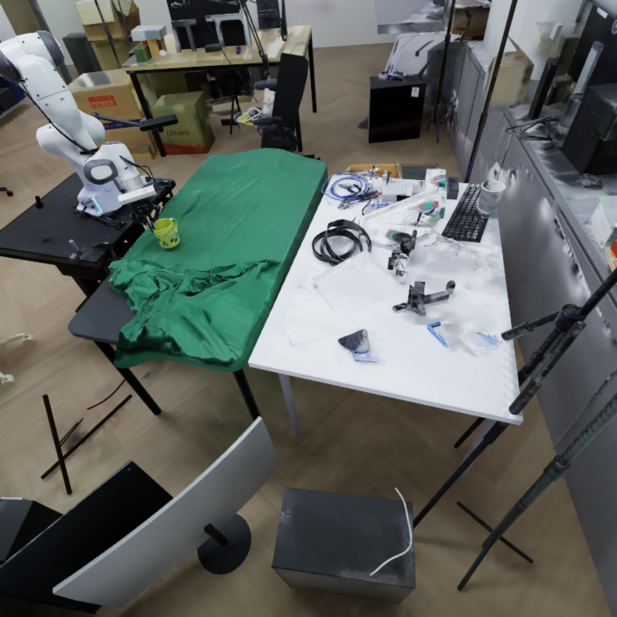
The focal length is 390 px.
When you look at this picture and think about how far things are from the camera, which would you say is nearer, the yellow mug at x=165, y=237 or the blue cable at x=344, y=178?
yellow mug
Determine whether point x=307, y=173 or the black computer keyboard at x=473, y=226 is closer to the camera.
black computer keyboard at x=473, y=226
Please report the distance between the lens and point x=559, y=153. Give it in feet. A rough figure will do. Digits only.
6
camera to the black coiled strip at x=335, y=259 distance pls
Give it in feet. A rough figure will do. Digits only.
5
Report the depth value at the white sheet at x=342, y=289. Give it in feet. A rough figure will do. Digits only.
5
